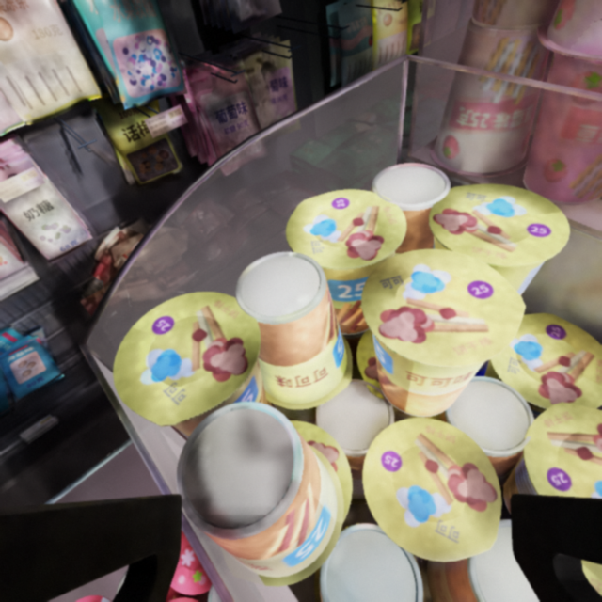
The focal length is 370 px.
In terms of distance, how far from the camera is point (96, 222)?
126.1 cm

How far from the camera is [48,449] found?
3.804 feet

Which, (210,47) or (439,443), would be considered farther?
(210,47)

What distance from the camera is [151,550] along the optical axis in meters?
0.070

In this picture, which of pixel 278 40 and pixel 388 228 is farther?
pixel 278 40

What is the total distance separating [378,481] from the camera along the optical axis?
0.201 meters

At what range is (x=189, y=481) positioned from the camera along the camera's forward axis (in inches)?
5.41

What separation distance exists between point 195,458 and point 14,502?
1386 mm

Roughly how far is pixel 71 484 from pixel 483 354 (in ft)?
0.832

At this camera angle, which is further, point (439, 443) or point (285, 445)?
point (439, 443)

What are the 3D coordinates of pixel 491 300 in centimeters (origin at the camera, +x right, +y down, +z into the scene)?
(8.8, 0.0, 17.0)

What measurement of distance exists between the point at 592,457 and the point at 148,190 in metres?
1.410

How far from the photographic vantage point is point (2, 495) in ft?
3.709

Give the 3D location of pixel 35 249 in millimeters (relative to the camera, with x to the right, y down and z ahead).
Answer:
(-855, -165, 1183)

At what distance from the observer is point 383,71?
0.719 feet

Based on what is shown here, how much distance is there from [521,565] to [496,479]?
0.127 m

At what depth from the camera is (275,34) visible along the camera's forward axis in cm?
131.8
